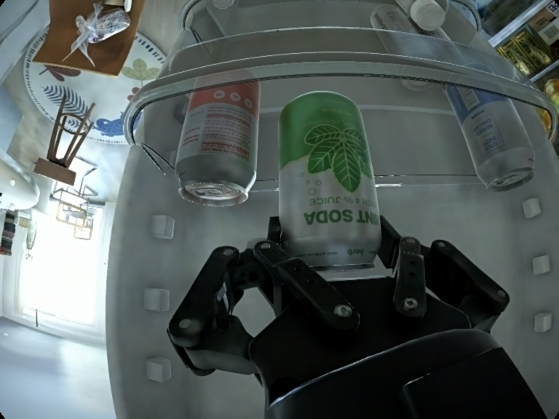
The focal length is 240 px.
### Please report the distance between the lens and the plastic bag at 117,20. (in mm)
Along the camera's viewing axis, the plastic bag at 117,20 is 384 millimetres out.

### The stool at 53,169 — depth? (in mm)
The stool at 53,169 sits 1122 millimetres from the camera.

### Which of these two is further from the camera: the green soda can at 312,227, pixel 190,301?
Comparing the green soda can at 312,227 with pixel 190,301, the object at greater depth is the green soda can at 312,227.

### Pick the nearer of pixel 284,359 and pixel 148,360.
Looking at pixel 284,359 and pixel 148,360, what sits nearer the lens is pixel 284,359.

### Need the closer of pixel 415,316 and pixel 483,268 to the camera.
Out of pixel 415,316 and pixel 483,268, closest to the camera is pixel 415,316.

